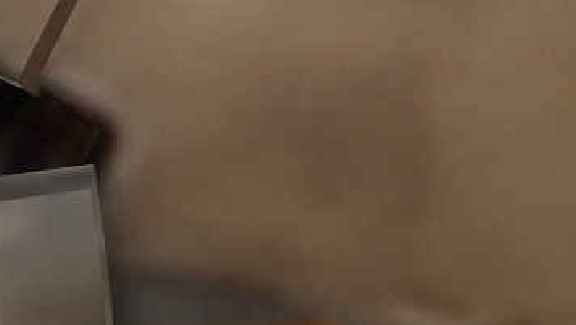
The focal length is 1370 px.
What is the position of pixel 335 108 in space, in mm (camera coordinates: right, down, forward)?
(4, -4, 101)

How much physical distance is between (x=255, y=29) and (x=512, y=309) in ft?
0.092

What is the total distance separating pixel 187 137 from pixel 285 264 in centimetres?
1.2

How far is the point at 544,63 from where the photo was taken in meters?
0.101

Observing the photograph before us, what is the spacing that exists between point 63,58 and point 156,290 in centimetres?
1.9

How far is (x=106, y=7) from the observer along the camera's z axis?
102mm

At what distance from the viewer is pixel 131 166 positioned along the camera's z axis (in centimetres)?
10.1

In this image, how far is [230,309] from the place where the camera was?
100 millimetres

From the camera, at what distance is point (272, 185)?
101 millimetres

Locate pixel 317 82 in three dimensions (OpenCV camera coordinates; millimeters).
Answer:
(2, -6, 101)

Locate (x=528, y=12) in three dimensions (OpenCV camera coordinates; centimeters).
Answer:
(1.8, -1.1, 10.1)

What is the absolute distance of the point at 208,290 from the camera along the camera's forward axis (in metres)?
0.100

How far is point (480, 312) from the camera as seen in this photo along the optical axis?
0.328 feet

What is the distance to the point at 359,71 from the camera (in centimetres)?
10.1

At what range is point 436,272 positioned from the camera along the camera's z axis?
10.0 centimetres
